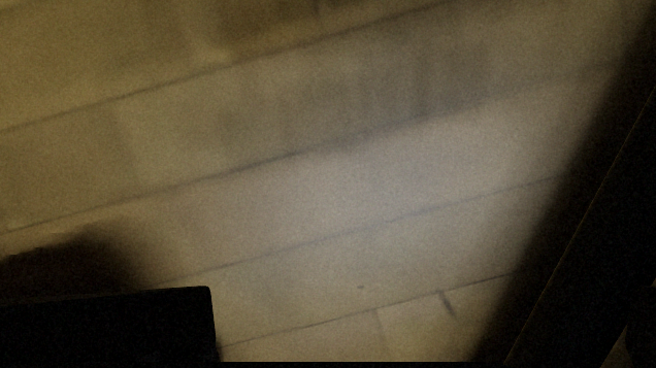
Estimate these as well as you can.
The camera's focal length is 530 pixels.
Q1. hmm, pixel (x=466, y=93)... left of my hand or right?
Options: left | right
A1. right

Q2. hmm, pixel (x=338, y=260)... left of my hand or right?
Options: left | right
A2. left

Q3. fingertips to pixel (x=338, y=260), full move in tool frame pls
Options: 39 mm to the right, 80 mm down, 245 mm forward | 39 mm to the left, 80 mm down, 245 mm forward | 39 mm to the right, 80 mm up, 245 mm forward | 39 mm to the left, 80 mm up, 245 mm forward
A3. 39 mm to the left, 80 mm down, 245 mm forward

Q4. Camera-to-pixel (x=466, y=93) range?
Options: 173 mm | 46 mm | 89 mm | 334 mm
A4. 334 mm

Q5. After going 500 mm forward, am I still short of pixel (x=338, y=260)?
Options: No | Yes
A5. No

